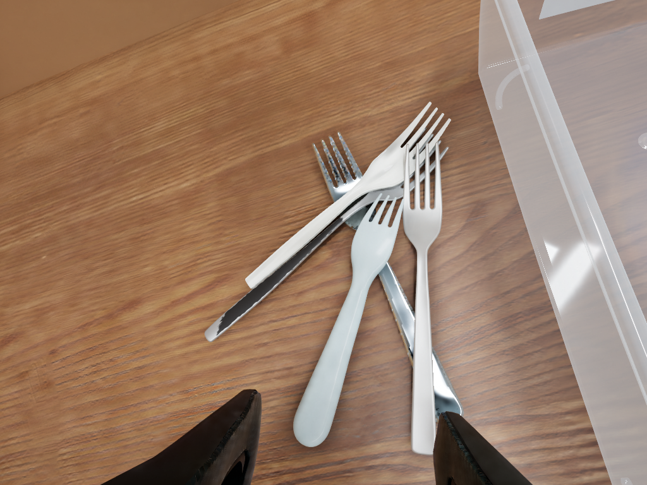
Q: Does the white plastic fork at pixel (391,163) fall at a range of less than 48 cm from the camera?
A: yes
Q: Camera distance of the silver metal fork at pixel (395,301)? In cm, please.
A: roughly 22.8 cm
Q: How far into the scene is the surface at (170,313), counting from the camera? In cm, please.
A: roughly 26.8 cm
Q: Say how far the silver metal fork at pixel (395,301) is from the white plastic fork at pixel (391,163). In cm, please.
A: roughly 9.3 cm
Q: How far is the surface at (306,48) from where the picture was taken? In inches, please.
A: roughly 12.3 in
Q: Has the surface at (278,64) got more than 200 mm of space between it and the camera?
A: yes
